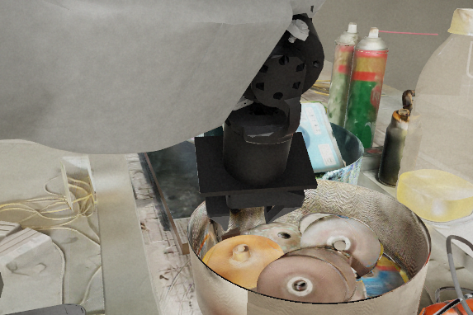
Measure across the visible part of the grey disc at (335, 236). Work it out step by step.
Physical size ≈ 10.1 cm
Edges: (309, 224), (379, 257)
Apparent size = √((379 - 309)² + (257 - 224)²) = 77 px
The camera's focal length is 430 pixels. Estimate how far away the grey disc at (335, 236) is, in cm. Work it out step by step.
Depth = focal length · physical size / apparent size = 430 · 10.1 / 77 = 56.4 cm
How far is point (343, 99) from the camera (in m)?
0.93
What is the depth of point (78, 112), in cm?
17.8
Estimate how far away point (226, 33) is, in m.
0.19
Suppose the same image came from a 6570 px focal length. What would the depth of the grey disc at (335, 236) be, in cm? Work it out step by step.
Depth = focal length · physical size / apparent size = 6570 · 10.1 / 77 = 861.8 cm
